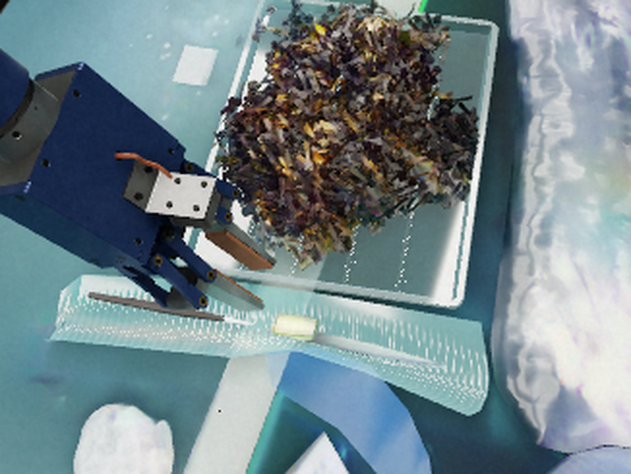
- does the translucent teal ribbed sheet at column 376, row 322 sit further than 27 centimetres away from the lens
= Yes.
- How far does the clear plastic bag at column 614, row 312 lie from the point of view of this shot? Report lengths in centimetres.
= 57.8
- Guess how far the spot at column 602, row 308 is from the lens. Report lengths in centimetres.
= 58.1
